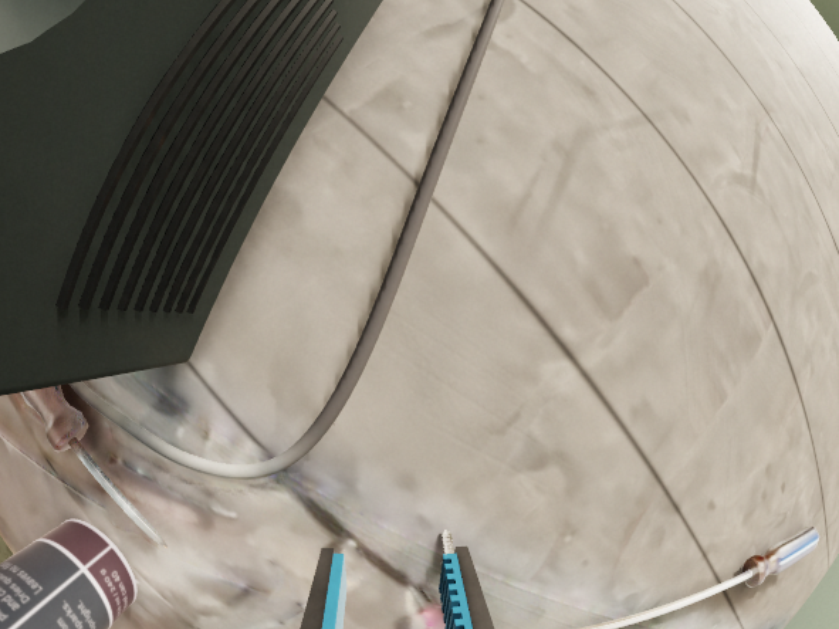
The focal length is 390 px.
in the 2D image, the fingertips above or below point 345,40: below
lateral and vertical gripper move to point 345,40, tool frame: 1.7 centimetres left and 16.7 centimetres up
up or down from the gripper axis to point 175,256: up
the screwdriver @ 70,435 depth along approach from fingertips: 2.6 centimetres
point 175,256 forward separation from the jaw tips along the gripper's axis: 0.8 centimetres
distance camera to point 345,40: 11.2 centimetres
